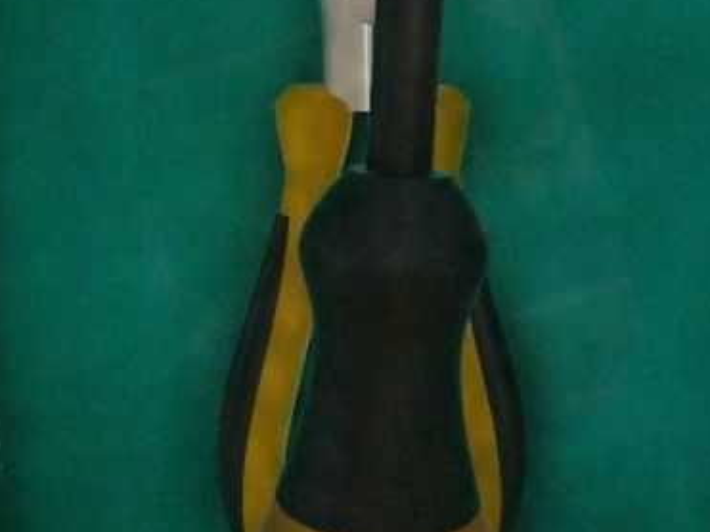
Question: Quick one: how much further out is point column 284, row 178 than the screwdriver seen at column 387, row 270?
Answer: It's 10.3 centimeters deeper.

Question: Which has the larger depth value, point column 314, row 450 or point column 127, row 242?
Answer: Point column 127, row 242 sits farther back.

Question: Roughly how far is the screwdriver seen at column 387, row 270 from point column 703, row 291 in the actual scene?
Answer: I'd say 12.2 centimeters.

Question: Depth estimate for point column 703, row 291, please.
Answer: Maybe 17.6 centimeters.

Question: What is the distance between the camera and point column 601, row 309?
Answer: Roughly 17.7 centimeters from the viewpoint.

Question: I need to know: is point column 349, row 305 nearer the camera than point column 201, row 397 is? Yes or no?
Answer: yes

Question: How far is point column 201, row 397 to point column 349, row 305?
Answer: It comes to 11.7 centimeters.

